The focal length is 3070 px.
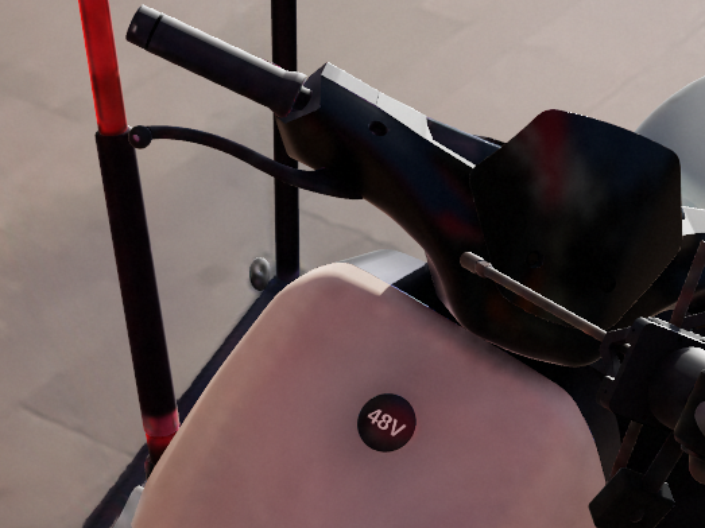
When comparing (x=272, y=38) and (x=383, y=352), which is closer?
(x=383, y=352)

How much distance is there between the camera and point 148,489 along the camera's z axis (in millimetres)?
2630

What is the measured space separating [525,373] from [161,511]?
12.99 inches

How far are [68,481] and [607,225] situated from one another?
5.223ft

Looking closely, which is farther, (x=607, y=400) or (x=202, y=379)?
(x=202, y=379)

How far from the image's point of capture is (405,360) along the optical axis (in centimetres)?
250.1

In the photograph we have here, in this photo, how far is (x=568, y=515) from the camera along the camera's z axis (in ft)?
8.135

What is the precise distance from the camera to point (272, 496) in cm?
249.6

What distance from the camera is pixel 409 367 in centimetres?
249.8

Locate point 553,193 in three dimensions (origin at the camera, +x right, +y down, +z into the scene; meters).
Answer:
(0.158, -0.056, 2.410)

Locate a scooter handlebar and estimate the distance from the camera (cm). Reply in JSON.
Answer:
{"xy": [415, 156], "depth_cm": 245.0}

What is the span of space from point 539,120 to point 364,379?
0.870 feet

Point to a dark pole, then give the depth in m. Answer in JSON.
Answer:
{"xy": [283, 8], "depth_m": 4.011}

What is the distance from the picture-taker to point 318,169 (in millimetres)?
2491

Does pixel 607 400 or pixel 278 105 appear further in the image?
pixel 278 105

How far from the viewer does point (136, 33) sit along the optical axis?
248.8cm

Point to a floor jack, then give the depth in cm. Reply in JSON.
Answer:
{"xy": [109, 109], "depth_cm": 337.4}

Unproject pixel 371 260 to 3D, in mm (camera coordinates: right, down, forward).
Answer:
(16, -3, 2568)

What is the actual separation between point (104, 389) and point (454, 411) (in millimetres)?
1622

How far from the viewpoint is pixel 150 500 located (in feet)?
8.515
